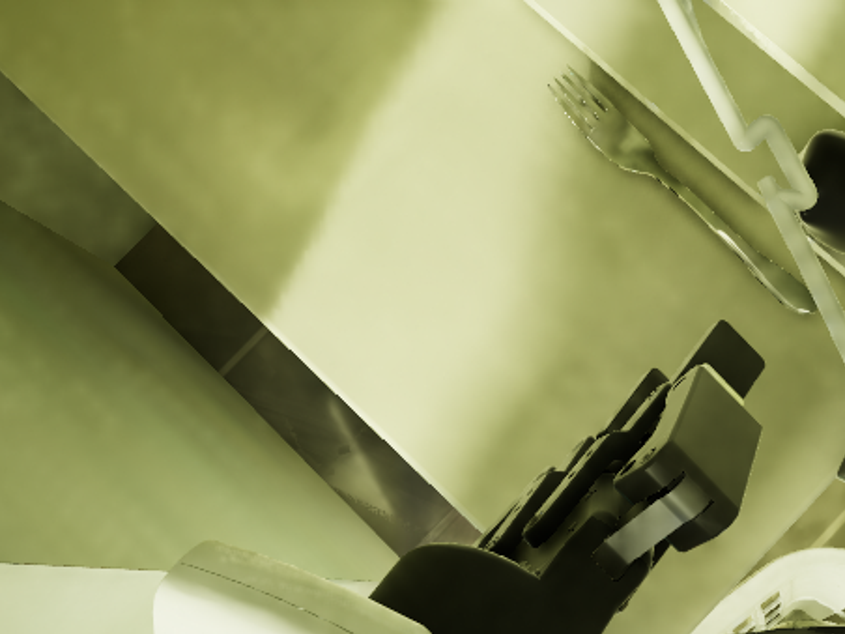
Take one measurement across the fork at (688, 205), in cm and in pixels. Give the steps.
Actual span ≈ 17.7 cm
Edges: (554, 78), (802, 313)
Span in pixels = √((802 − 554)² + (313 − 78)²) = 342 px
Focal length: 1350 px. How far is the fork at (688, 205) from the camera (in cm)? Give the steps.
Depth = focal length × actual span / span in pixels = 1350 × 17.7 / 342 = 69.9 cm
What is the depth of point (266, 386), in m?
1.552
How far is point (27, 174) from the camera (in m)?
1.337
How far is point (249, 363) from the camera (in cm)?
155.9
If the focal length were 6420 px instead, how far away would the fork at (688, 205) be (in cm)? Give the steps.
Depth = focal length × actual span / span in pixels = 6420 × 17.7 / 342 = 332.3 cm
